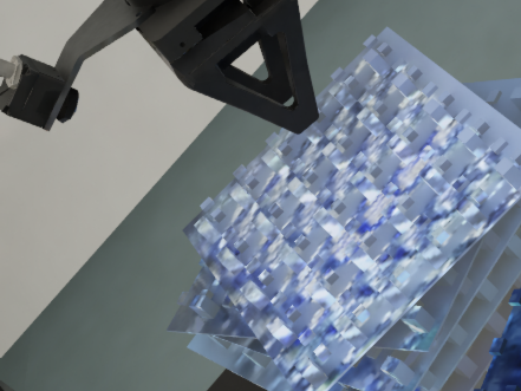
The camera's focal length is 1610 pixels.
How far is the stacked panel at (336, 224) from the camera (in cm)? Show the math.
Real size ≈ 15.4 cm
Edges: (243, 318), (471, 91)
Size in pixels = sqrt((471 - 243)^2 + (318 - 91)^2) = 322 px
Depth = focal length * real size / size in pixels = 1610 * 15.4 / 322 = 77.0 cm
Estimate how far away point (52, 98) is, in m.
0.759
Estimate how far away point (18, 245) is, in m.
2.598
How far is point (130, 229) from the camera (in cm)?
264.0
